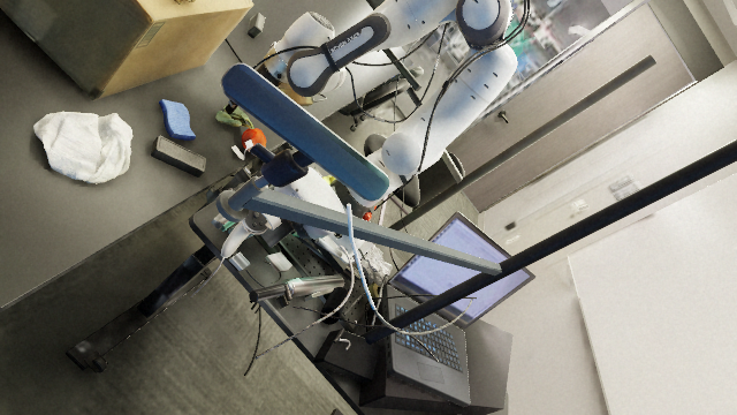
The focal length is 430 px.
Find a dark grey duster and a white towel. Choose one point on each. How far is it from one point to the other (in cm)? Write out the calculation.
Dark grey duster: at (171, 149), depth ≈ 102.3 cm
White towel: at (91, 150), depth ≈ 84.8 cm
Offset in the image plane ≈ 8.1 cm
Depth offset = 102.3 - 84.8 = 17.5 cm
Distance = √(offset in the image plane² + depth offset²) = √(8.1² + 17.5²) = 19.3 cm
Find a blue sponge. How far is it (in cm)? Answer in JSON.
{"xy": [172, 117], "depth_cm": 110.5}
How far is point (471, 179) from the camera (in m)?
1.309
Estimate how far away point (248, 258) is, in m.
0.992
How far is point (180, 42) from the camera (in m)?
1.043
